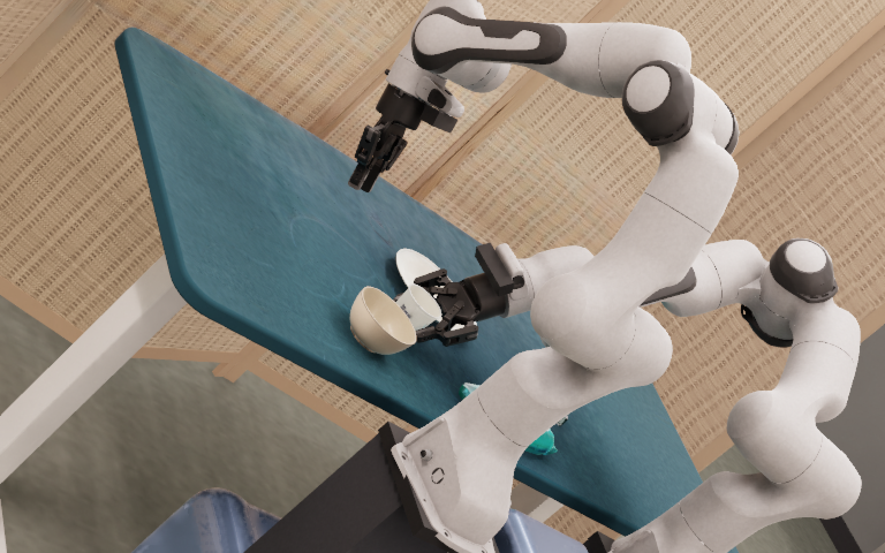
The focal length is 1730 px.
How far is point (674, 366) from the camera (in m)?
3.807
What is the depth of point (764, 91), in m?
3.723
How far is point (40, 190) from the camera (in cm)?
325.4
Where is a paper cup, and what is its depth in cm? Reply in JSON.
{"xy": [414, 309], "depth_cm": 274.1}
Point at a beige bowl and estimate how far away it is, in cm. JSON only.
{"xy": [375, 322], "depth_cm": 263.0}
